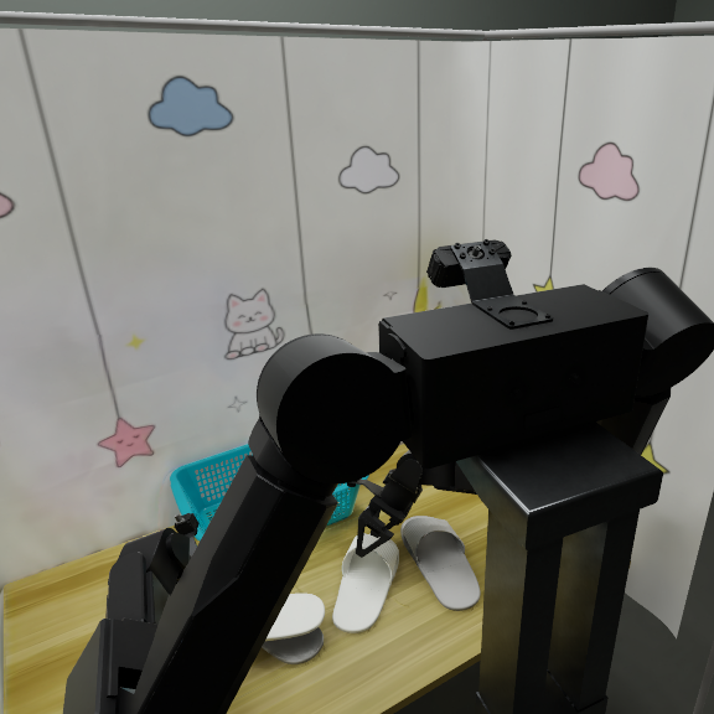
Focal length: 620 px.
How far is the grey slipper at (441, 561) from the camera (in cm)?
125.3
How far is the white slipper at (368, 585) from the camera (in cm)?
116.2
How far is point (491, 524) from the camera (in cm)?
62.9
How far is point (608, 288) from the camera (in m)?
0.73
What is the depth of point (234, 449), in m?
1.33
